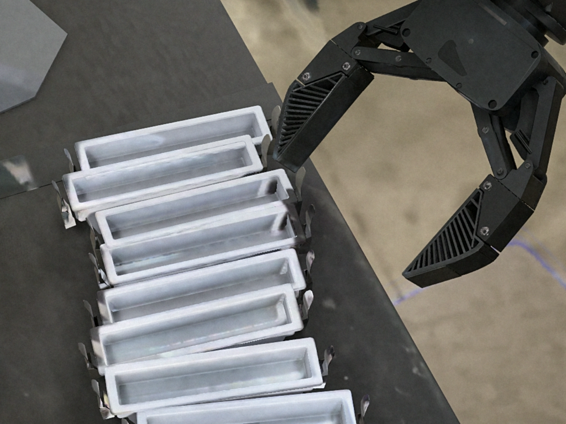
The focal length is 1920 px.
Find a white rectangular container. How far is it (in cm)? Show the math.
Position in the image: (267, 367)
Endpoints: (97, 398), (328, 365)
Size in pixels = √((328 − 97)² + (398 − 365)²) = 233 px
Physical size ≈ 15.1 cm
Distance = focal length × physical size / size in pixels = 1920 × 15.1 / 233 = 124.4 cm
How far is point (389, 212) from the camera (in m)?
2.594
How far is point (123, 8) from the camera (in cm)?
150.4
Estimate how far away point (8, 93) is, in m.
1.439
